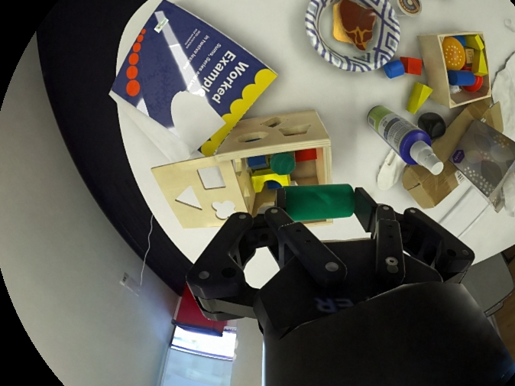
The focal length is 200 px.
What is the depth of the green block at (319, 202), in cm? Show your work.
Actual size ~ 3.0 cm
Edge pixels: (318, 184), (320, 219)
Apparent size = sqrt((320 - 318)**2 + (219 - 184)**2) = 35 px
Distance = focal length * actual size / apparent size = 200 * 3.0 / 35 = 17.1 cm
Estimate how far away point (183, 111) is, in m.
0.289
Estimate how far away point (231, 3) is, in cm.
22.2
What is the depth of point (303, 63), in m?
0.288
